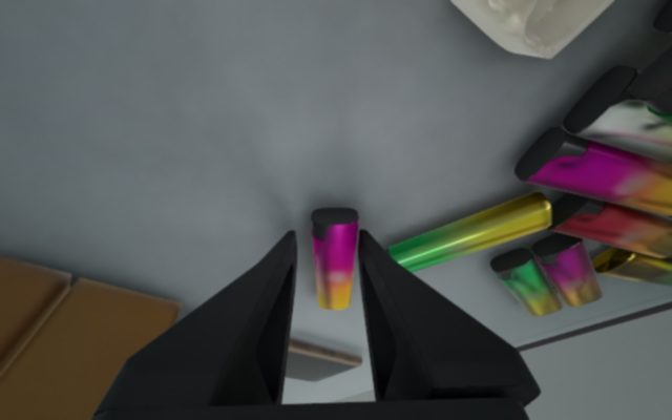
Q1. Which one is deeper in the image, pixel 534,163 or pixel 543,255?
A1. pixel 543,255

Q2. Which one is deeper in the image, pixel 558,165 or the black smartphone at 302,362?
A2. black smartphone at 302,362

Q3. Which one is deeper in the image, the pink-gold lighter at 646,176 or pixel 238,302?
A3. pink-gold lighter at 646,176

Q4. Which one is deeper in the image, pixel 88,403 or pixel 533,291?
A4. pixel 533,291

